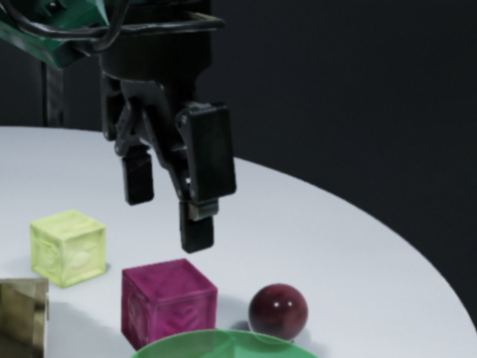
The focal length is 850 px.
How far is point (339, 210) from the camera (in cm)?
103.7
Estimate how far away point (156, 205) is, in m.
1.029
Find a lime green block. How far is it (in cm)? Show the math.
Pixel: (77, 258)
Edges: (31, 249), (105, 249)
Apparent span = 105 - 31 = 74 px
Real span: about 7.4 cm
Depth = focal length * real span / apparent span = 850 * 7.4 / 74 = 85.0 cm
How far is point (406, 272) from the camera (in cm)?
88.7
